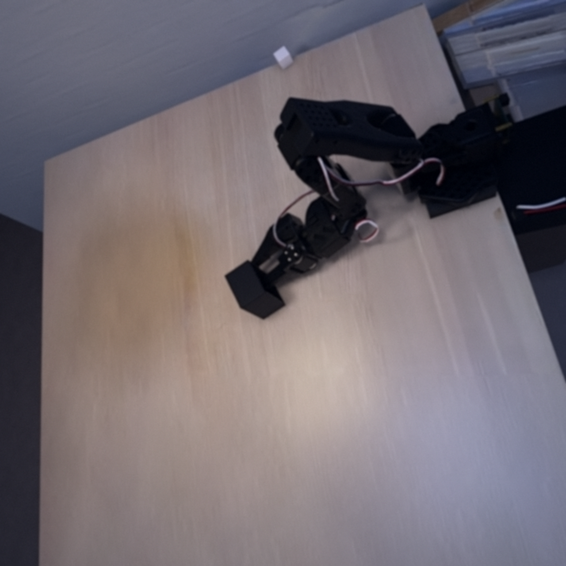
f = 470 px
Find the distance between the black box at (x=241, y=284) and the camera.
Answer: 568 mm
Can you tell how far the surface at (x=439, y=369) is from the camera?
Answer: 527 mm
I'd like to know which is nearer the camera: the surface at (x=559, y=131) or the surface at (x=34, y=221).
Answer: the surface at (x=559, y=131)
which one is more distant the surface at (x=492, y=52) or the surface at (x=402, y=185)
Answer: the surface at (x=492, y=52)
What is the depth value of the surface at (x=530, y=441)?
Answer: 477 mm
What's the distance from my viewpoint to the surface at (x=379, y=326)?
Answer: 565 mm
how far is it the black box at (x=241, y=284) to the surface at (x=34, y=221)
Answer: 851 mm
